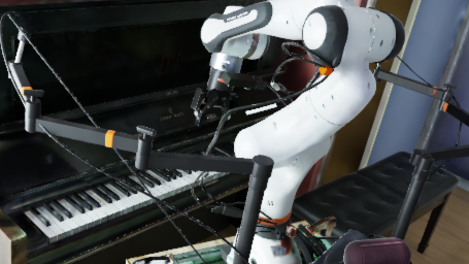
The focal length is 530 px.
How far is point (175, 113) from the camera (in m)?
1.924
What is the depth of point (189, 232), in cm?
258.4
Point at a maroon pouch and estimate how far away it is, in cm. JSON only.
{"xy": [357, 256], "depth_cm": 114.9}
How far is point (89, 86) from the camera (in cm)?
169.4
